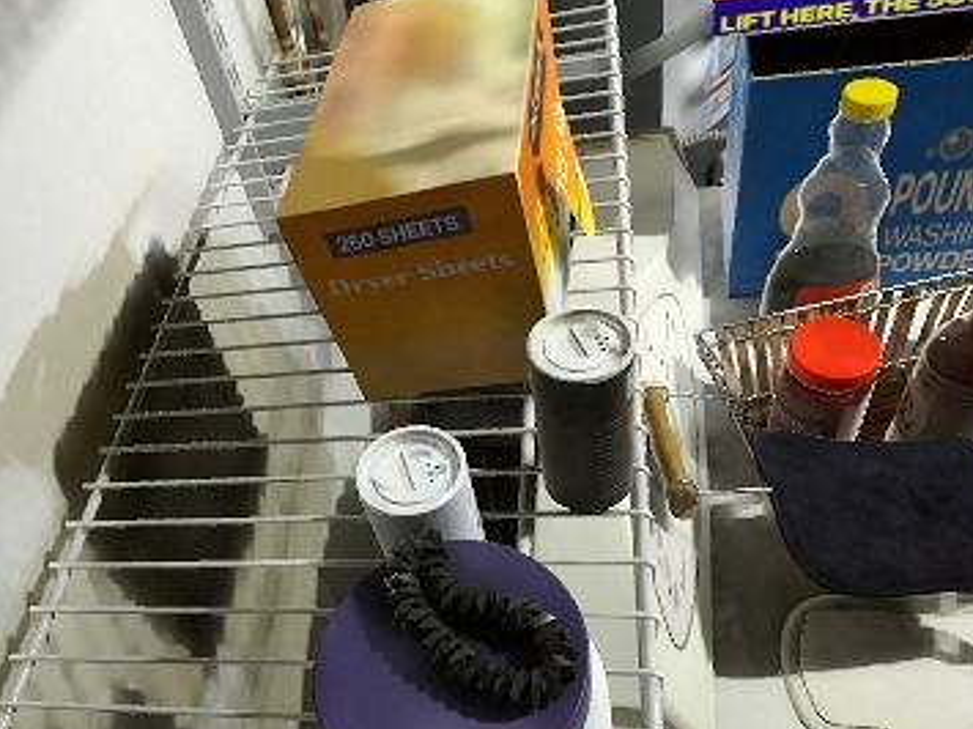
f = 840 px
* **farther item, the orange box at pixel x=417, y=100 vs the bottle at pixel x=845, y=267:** the bottle
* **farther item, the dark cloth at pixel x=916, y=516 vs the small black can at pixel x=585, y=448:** the dark cloth
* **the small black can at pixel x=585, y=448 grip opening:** 4 centimetres
